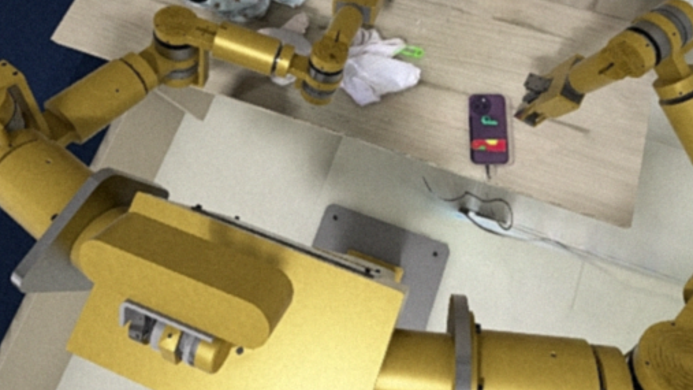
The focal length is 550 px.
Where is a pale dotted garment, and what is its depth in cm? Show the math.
Position in the image: (376, 54)
Edges: (369, 102), (393, 38)
Span in the image = sqrt((393 - 369)**2 + (102 - 38)**2) = 68 px
Physical span ~ 15.1 cm
Depth = focal length * physical span / span in the image = 550 * 15.1 / 68 = 122.1 cm
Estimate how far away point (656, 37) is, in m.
0.693
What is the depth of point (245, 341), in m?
0.385
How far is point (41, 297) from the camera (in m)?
1.612
